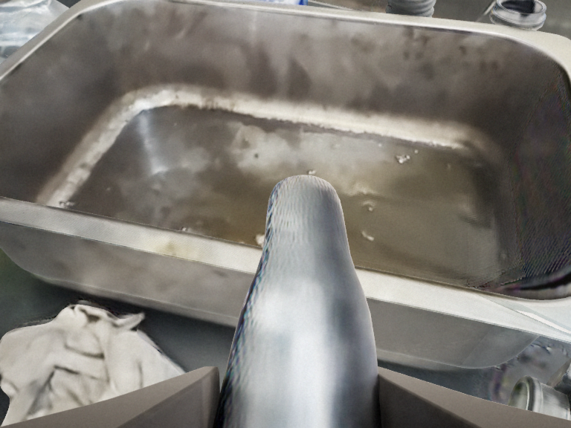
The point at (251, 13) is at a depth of 477 millimeters.
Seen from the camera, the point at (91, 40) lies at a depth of 487 millimeters.
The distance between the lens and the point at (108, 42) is 508 millimeters.
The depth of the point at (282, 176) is 493 millimeters.
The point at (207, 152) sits 521 millimeters from the camera.
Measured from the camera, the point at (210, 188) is 483 millimeters away.
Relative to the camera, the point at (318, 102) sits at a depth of 534 millimeters.
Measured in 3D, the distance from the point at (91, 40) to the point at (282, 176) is 251 millimeters.
